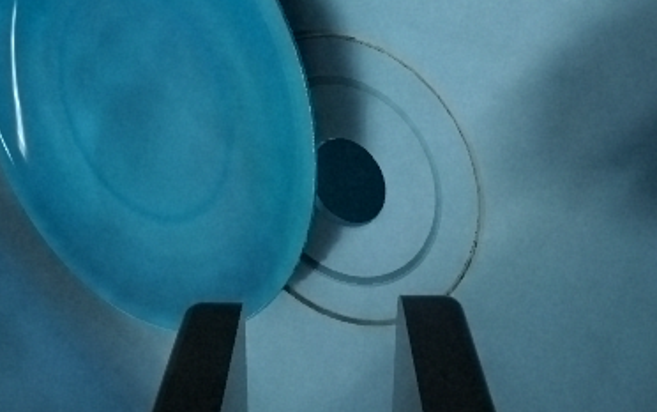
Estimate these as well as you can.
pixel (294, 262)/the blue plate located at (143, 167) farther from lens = The blue plate located at (143, 167)
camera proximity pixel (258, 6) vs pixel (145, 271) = Pixel (258, 6)
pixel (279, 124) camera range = 14.5 cm
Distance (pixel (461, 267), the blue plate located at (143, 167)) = 7.4 cm
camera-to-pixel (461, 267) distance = 14.4 cm
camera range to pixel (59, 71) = 17.8 cm
